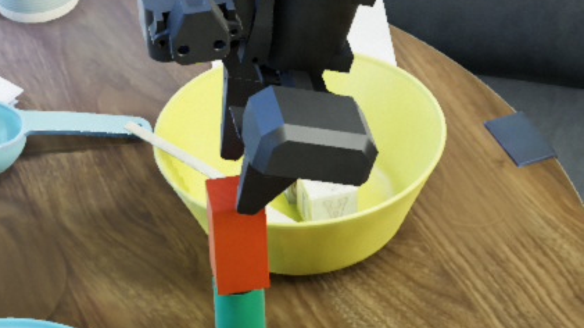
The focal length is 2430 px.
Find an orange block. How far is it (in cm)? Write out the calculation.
Position in the image: (235, 260)
Endpoints: (233, 175), (242, 291)
Size in the image = √((242 − 233)² + (291 − 175)²) = 116 px
Real size ≈ 6.6 cm
Depth = focal length × real size ÷ size in the image = 2430 × 6.6 ÷ 116 = 138.3 cm
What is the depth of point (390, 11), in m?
2.668
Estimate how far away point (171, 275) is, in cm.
144.9
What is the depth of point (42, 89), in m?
1.607
